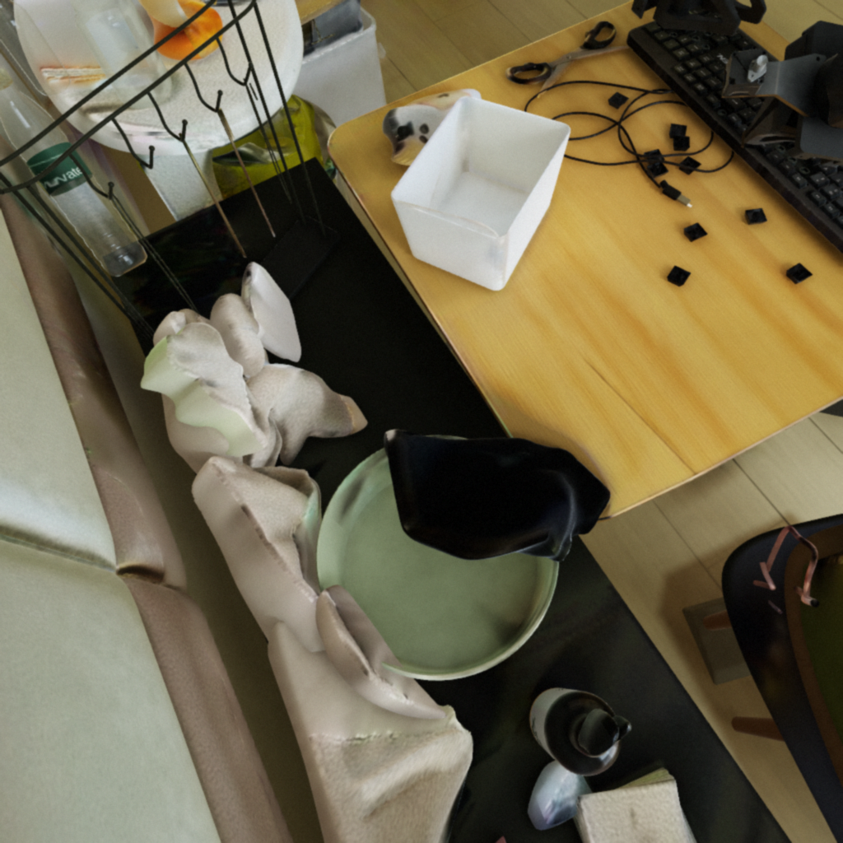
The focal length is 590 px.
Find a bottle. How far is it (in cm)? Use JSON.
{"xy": [591, 726], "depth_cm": 35.0}
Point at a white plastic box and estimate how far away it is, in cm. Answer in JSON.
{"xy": [472, 207], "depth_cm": 66.5}
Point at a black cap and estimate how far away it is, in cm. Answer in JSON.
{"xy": [431, 488], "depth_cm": 49.4}
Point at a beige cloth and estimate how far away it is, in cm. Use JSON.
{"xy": [419, 751], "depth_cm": 47.2}
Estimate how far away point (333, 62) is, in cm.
123.5
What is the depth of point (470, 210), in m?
0.66
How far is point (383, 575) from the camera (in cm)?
58.4
